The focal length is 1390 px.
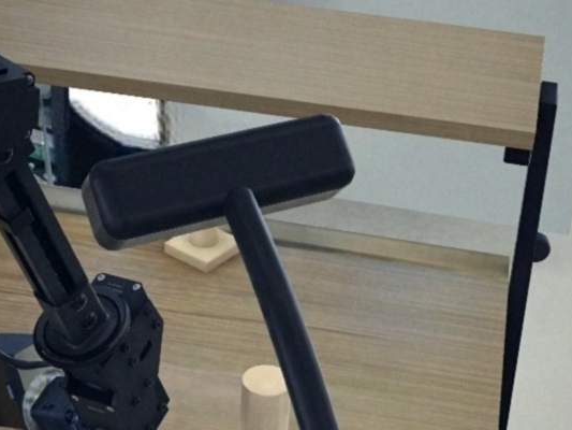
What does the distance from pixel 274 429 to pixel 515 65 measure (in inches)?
17.30

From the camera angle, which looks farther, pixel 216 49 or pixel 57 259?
pixel 216 49

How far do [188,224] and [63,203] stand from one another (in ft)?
2.325

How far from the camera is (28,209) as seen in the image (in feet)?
1.992

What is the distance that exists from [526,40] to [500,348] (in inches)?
11.59

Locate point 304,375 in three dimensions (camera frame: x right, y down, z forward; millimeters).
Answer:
(6, 49, 421)

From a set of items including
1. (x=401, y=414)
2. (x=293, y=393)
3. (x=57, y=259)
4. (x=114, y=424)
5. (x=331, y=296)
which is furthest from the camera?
(x=331, y=296)

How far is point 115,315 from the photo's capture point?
0.675 m

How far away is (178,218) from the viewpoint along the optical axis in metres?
0.461

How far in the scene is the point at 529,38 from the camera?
1.178 metres

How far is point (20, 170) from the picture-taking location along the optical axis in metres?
0.598

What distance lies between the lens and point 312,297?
3.475 ft

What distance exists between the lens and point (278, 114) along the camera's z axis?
3.459ft

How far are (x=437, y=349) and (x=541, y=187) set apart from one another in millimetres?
174

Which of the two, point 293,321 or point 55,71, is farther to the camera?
point 55,71

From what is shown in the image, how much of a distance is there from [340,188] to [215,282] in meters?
0.586

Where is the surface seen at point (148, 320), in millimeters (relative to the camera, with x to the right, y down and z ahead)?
(-69, 53, 704)

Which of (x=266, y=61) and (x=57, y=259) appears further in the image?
(x=266, y=61)

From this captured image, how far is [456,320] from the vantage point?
104.5cm

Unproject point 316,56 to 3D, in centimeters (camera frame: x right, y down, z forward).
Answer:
(2.4, -12.7, 111.7)

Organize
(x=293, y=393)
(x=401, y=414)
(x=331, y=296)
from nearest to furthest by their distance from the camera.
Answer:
(x=293, y=393), (x=401, y=414), (x=331, y=296)

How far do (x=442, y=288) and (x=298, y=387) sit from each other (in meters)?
0.671

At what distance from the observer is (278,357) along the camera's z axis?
1.401 feet
